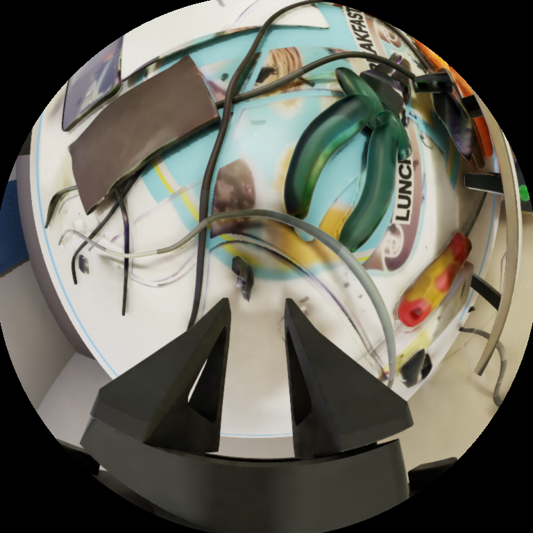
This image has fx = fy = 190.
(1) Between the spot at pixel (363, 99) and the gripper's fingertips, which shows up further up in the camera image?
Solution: the spot at pixel (363, 99)
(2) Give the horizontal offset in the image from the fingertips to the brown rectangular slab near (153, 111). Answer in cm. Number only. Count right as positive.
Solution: -6.3
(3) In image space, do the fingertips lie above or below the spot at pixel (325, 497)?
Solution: above
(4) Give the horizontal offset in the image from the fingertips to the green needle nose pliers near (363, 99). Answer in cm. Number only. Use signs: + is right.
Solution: 5.8
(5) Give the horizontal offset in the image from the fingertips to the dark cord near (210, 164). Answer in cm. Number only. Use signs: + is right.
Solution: -2.7
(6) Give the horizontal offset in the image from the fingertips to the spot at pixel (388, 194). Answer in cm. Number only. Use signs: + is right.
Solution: 7.6
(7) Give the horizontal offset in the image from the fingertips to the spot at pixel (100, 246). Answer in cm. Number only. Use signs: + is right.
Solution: -10.6
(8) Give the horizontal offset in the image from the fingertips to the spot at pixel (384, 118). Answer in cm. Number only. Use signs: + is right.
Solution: 7.3
